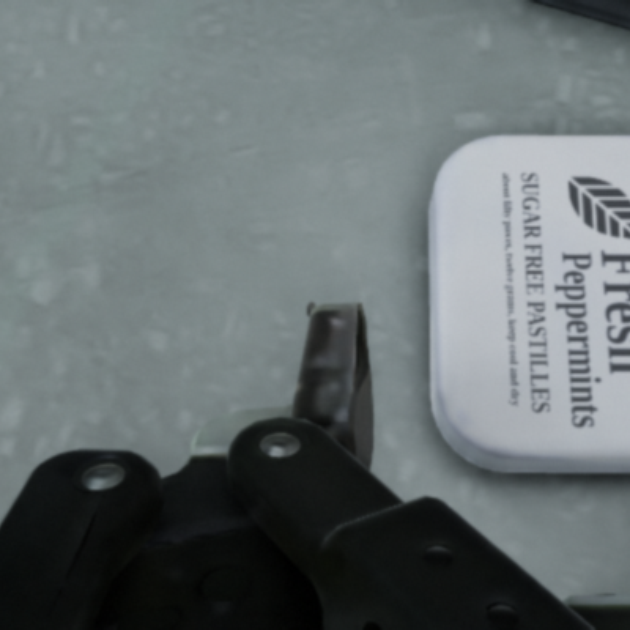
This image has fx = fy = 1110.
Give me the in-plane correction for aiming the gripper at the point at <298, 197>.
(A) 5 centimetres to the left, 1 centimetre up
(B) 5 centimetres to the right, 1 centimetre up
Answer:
(A) 5 centimetres to the left, 1 centimetre up
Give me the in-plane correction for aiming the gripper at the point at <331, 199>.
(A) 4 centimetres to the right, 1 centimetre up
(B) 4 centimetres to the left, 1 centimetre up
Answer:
(B) 4 centimetres to the left, 1 centimetre up
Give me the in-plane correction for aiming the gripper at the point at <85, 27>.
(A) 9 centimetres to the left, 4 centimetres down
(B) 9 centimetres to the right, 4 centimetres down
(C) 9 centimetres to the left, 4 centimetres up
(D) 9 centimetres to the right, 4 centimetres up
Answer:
(C) 9 centimetres to the left, 4 centimetres up
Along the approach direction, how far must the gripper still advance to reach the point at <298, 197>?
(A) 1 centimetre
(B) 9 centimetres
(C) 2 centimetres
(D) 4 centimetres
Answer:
(D) 4 centimetres
